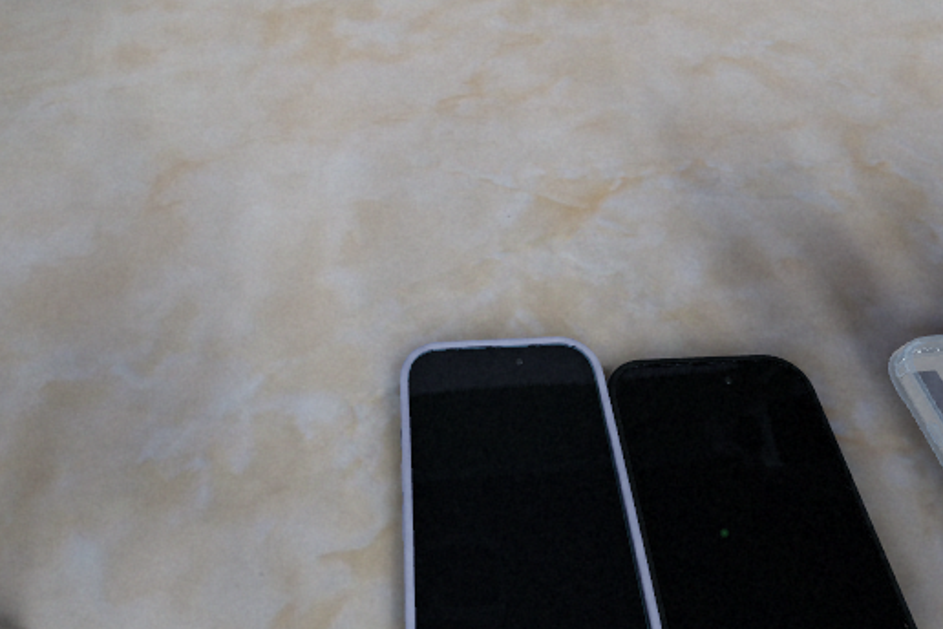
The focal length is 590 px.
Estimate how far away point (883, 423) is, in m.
0.223
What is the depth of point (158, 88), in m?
0.335
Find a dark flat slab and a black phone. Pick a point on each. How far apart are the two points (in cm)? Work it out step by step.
Dark flat slab: pixel (803, 558), depth ≈ 18.6 cm
Black phone: pixel (529, 489), depth ≈ 19.9 cm
Difference in the image plane ≈ 8.5 cm
Depth difference = 19.9 − 18.6 = 1.3 cm
Total distance = √(difference in the image plane² + depth difference²) = √(8.5² + 1.3²) = 8.6 cm
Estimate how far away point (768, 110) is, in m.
0.321
